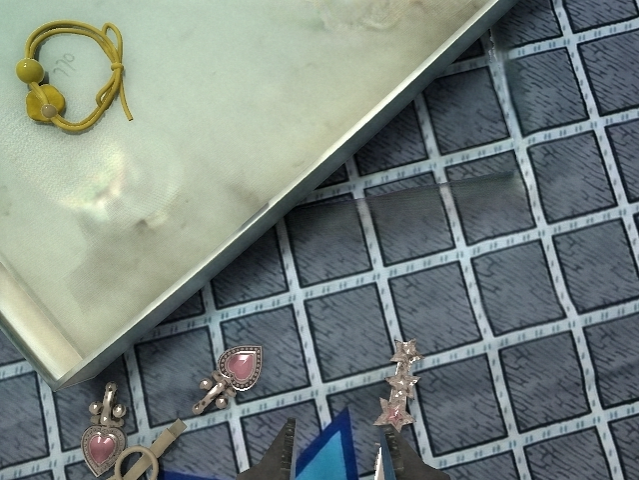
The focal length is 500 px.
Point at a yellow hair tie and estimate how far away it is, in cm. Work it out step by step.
Location: (41, 98)
Endpoints: (22, 81), (123, 68)
Apparent span = √((123 − 22)² + (81 − 68)²) = 102 px
Physical span ≈ 4.6 cm
Distance = focal length × physical span / apparent span = 500 × 4.6 / 102 = 22.5 cm
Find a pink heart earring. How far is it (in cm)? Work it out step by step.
Location: (107, 450)
Endpoints: (104, 396), (104, 473)
Apparent span = 473 − 396 = 77 px
Physical span ≈ 3.3 cm
Distance = focal length × physical span / apparent span = 500 × 3.3 / 77 = 21.4 cm
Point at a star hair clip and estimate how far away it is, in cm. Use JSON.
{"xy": [390, 412], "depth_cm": 21.1}
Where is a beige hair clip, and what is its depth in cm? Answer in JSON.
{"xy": [166, 434], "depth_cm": 21.2}
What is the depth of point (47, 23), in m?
0.236
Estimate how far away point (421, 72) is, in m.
0.202
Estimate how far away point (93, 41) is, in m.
0.237
